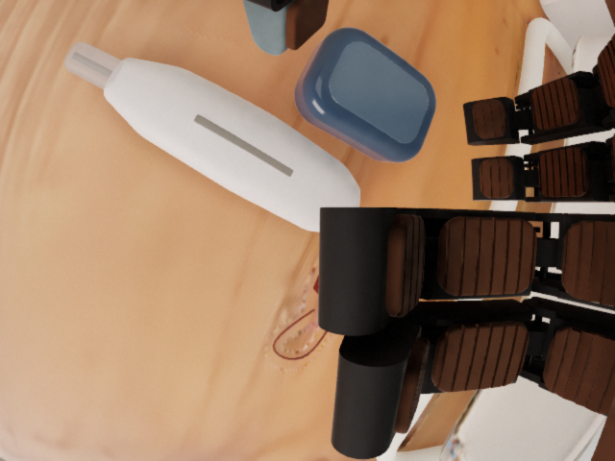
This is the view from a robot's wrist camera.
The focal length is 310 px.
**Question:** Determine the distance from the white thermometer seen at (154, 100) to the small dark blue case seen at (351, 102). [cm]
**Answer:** 7.7

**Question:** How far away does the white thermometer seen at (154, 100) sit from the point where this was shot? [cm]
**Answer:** 9.7

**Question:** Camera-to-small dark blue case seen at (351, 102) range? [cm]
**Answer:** 11.3

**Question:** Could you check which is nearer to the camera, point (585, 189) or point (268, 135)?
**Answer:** point (585, 189)

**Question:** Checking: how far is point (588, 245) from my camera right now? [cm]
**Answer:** 4.6

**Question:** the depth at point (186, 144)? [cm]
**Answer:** 10.6

